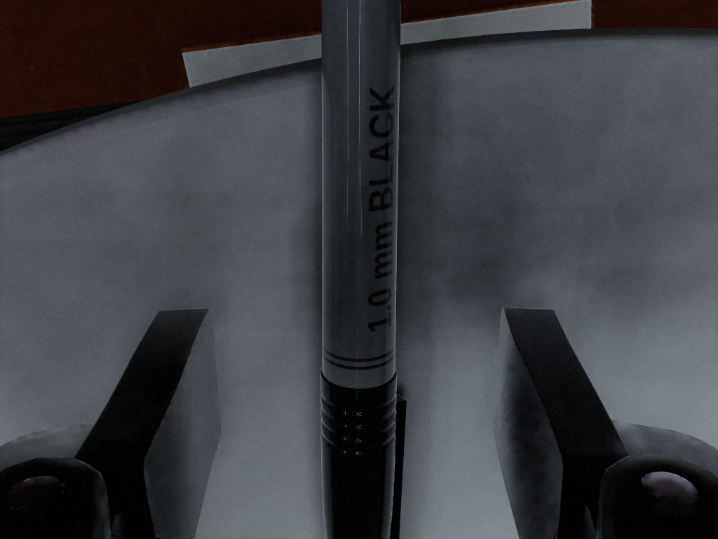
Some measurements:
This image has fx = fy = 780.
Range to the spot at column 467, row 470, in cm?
It's about 14.8 centimetres away.

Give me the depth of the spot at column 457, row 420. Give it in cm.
Looks like 14.3 centimetres.

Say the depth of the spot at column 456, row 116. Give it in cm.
Approximately 12.2 centimetres.

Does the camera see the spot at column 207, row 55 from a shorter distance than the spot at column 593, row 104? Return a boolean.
False

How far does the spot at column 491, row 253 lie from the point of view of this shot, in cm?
I'd say 13.1 centimetres.

